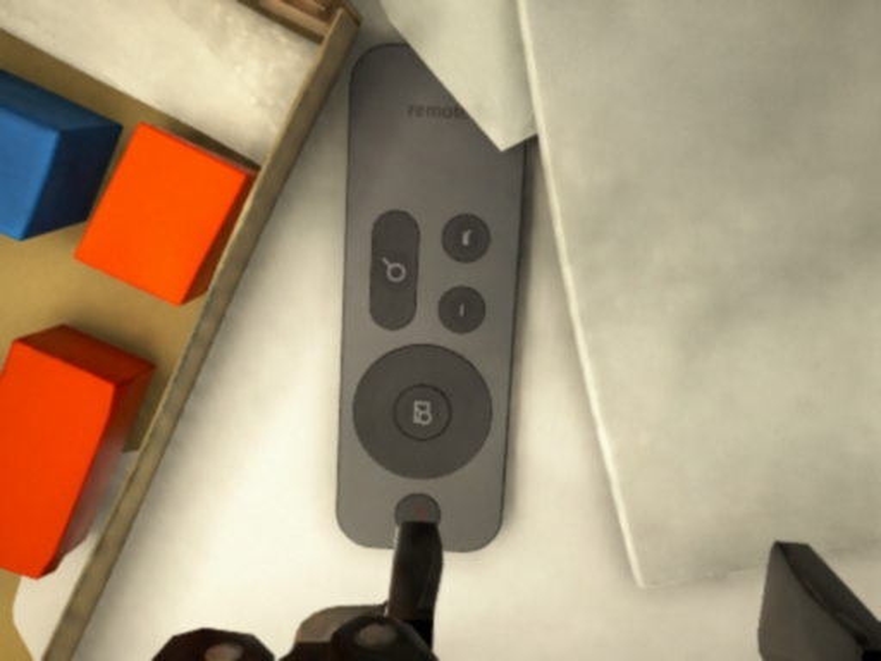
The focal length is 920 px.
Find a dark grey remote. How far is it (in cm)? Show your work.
Location: (417, 321)
Edge pixels: (342, 294), (516, 301)
Apparent span = sqrt((516 - 342)**2 + (301 - 294)**2) = 174 px
True span ~ 4.8 cm
Distance from the camera = focal length * true span / apparent span = 920 * 4.8 / 174 = 25.4 cm
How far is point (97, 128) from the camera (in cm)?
23.7
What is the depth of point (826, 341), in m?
0.252
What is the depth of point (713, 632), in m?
0.279
